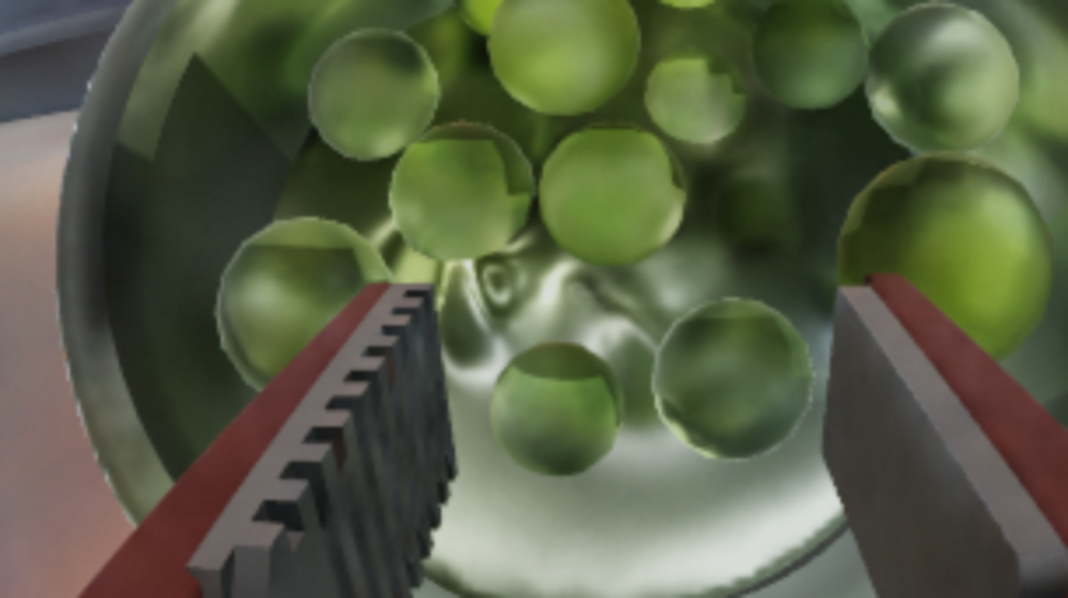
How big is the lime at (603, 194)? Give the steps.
Actual span ≈ 2.3 cm
Edge pixels: (539, 194), (685, 194)
Span in pixels = 685 - 539 = 146 px
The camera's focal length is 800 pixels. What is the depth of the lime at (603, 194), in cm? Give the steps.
Depth = focal length · actual span / span in pixels = 800 · 2.3 / 146 = 12.6 cm
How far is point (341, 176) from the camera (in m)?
0.138
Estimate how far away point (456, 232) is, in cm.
12.3
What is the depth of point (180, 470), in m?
0.082
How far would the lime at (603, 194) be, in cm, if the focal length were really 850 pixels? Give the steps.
Depth = focal length · actual span / span in pixels = 850 · 2.3 / 146 = 13.4 cm
